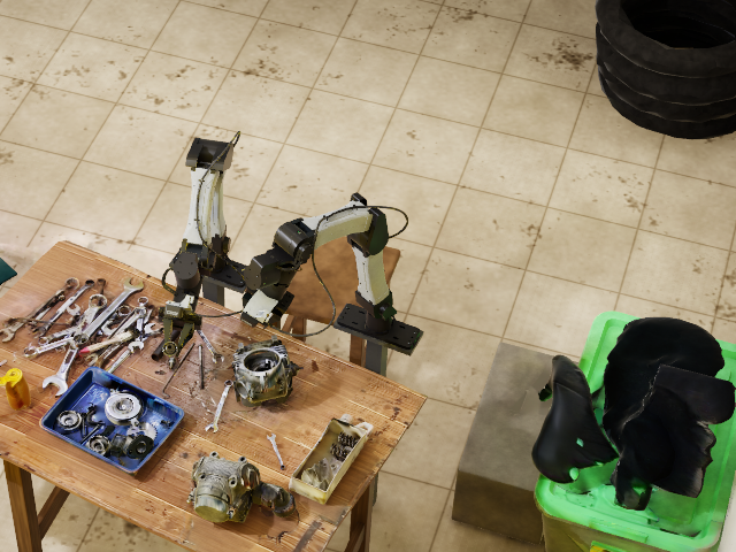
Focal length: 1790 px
A string stretched from the squeeze bottle @ (17, 381) to the blue parts tray @ (90, 381) would measure 0.2 m.
Looking through the camera, the round metal cover @ (123, 409) is about 4.2 m away.
Along the depth axis, the point at (445, 255) lies beyond the blue parts tray @ (90, 381) by 1.4 m.
The 3D distance between the cut jerry can @ (312, 459) and the round metal cover @ (123, 409) comes to 0.5 m.
Measured from the camera, the cut jerry can @ (312, 459) is 4.1 m away.
In this photo, of the squeeze bottle @ (17, 381) and the point at (464, 513), the more distant one is the point at (464, 513).
